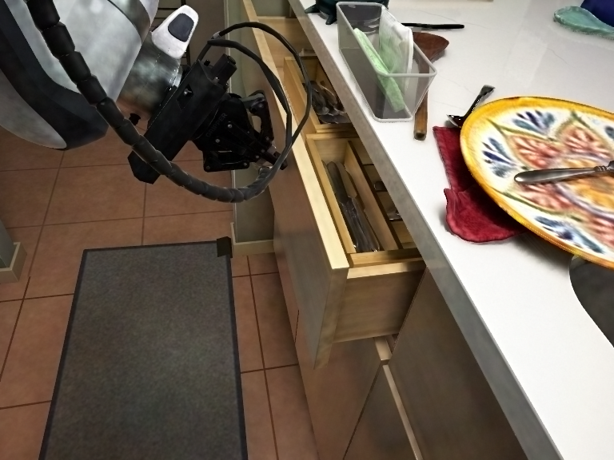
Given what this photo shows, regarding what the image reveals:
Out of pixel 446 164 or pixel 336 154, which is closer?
pixel 446 164

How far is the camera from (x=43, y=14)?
0.16 m

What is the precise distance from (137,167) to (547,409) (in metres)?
0.41

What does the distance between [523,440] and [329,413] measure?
0.67m

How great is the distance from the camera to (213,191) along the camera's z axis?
248 millimetres

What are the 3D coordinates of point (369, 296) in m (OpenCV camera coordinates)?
(0.072, 0.077, 0.513)

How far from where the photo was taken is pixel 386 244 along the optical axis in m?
0.63

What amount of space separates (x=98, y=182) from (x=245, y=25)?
1.56 m

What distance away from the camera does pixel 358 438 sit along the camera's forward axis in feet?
2.39

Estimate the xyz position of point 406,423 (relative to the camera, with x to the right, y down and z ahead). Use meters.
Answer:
(0.120, 0.233, 0.536)

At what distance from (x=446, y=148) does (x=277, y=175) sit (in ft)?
0.94

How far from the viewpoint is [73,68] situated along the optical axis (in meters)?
0.17

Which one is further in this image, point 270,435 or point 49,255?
point 49,255

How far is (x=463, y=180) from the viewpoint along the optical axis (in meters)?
0.46

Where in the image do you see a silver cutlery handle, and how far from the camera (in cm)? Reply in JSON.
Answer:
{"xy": [521, 178], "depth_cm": 43.3}

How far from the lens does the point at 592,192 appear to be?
17.31 inches

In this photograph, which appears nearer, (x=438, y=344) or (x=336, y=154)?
(x=438, y=344)

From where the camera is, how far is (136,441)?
111.1 centimetres
